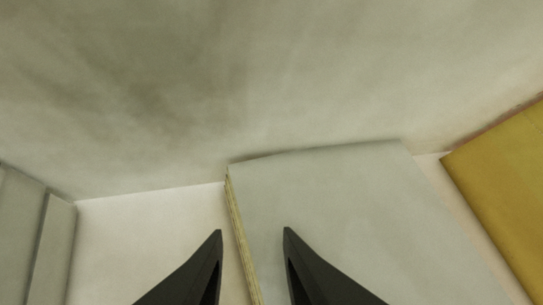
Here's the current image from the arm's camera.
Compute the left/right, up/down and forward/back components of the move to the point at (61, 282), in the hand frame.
Move 13.0 cm to the left, 5.1 cm down and 1.4 cm forward.
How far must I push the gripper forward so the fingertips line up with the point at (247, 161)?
About 6.1 cm along the axis.
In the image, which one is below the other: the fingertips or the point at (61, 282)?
The point at (61, 282) appears below the fingertips in the image.
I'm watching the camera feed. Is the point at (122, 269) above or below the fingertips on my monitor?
The point at (122, 269) appears below the fingertips in the camera image.
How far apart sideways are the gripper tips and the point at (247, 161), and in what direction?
About 0.3 cm to the left.
